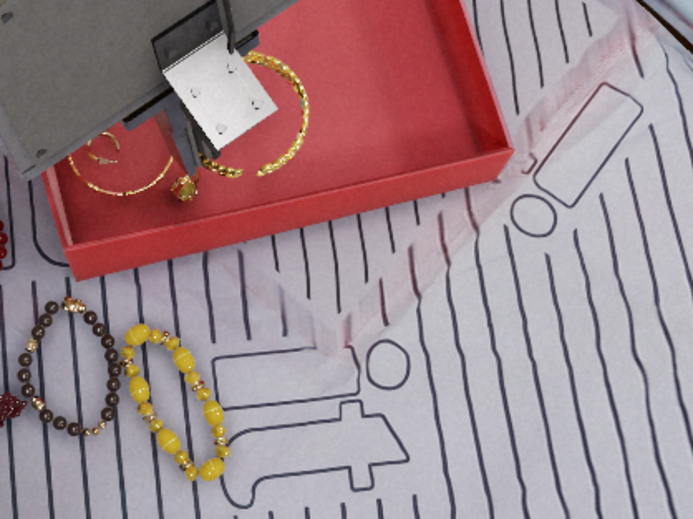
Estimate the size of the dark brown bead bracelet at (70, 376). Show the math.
True span: about 5.9 cm
Edges: (48, 422), (97, 323)
Apparent span = sqrt((97 - 48)^2 + (422 - 323)^2) = 110 px
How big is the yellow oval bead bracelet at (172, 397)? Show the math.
True span: about 9.2 cm
Edges: (133, 327), (217, 478)
Apparent span = sqrt((217 - 133)^2 + (478 - 327)^2) = 173 px
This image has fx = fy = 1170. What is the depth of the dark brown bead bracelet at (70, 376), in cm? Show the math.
Depth = focal length * true span / apparent span = 1170 * 5.9 / 110 = 62.8 cm
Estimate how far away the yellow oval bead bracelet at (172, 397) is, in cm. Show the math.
Depth = focal length * true span / apparent span = 1170 * 9.2 / 173 = 62.2 cm
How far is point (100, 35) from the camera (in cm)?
38.7
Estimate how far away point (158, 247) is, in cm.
62.0
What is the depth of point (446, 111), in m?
0.67
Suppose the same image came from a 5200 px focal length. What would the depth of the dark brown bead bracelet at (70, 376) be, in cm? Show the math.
Depth = focal length * true span / apparent span = 5200 * 5.9 / 110 = 278.9 cm
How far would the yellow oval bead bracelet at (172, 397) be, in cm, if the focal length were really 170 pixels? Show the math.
Depth = focal length * true span / apparent span = 170 * 9.2 / 173 = 9.0 cm
